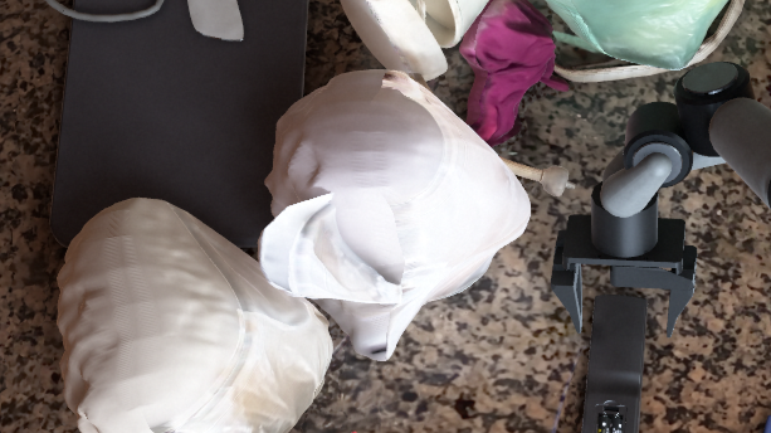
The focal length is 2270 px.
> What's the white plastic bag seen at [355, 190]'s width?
around 0.22 meters
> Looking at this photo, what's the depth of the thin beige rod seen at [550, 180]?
around 2.05 meters
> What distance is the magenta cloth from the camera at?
around 2.10 meters
